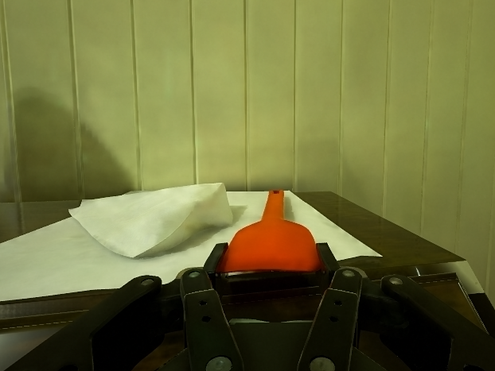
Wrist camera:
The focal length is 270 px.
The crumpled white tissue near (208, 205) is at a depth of 0.255 meters.
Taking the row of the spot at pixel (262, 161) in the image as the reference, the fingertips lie below it.
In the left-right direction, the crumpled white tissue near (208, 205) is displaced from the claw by 0.059 meters left.
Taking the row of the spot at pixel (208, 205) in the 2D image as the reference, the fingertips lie below it.
